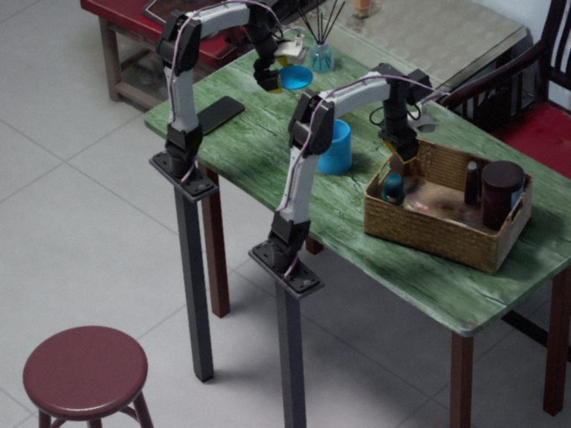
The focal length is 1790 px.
What depth does the camera see the teal bottle at 324,61 at? Report lengths in m. Leave out the unit.
Answer: 4.95
What's the depth to the stool at 87,368? Report lengths in m. Leave out the unit.
Answer: 4.57
I'm wondering how far the teal bottle at 324,61 is from the black phone at 215,116. Report lengths in m. Leave out the unit.
Answer: 0.36
distance camera the black phone at 215,116
Report lengths in m. Leave out the unit.
Answer: 4.83
Depth reading at the furniture at 108,35? Report lengths in m. Leave out the unit.
Answer: 5.97
Give me the range from the camera to pixel 239,174. Report lengths in m. Leave out the unit.
Answer: 4.66
What distance is pixel 191,102 from the camera at? Report lengths in m. Leave out the unit.
Answer: 4.51
